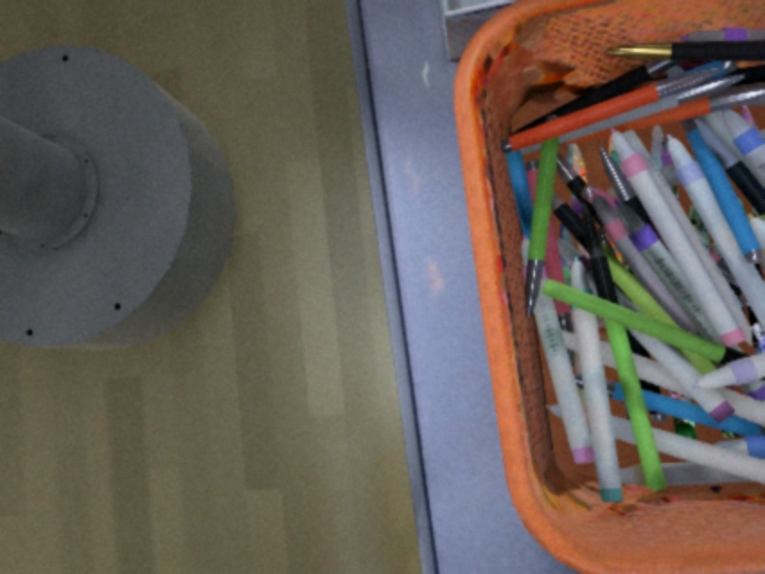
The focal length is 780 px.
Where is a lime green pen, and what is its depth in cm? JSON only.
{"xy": [640, 298], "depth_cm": 39.2}
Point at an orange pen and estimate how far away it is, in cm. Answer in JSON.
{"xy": [679, 112], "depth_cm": 38.7}
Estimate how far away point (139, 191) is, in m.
1.25
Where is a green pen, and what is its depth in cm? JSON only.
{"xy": [543, 191], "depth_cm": 40.1}
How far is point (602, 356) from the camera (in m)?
0.39
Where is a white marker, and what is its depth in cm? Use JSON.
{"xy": [688, 252], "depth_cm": 37.8}
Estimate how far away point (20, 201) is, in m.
1.11
